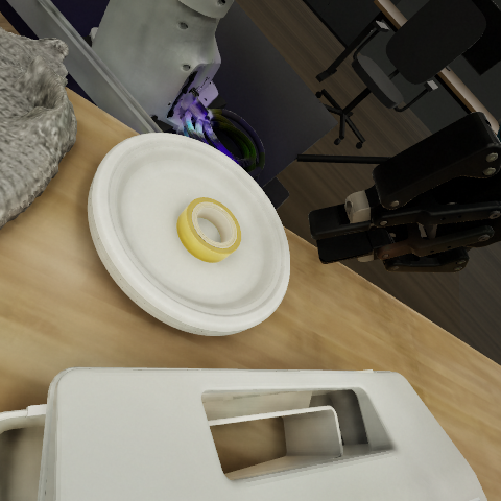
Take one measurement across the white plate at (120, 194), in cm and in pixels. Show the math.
Real span ≈ 14.5 cm
Edge pixels: (106, 153), (269, 316)
Span in pixels = √((269 − 106)² + (316 − 153)²) = 231 px
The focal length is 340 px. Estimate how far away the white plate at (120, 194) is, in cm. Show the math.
Depth = focal length × real span ÷ span in pixels = 340 × 14.5 ÷ 231 = 21.3 cm
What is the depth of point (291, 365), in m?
0.244
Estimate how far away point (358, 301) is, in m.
0.326
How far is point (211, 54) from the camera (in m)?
0.449
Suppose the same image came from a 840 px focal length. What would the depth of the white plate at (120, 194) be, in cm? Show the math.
Depth = focal length × real span ÷ span in pixels = 840 × 14.5 ÷ 231 = 52.7 cm
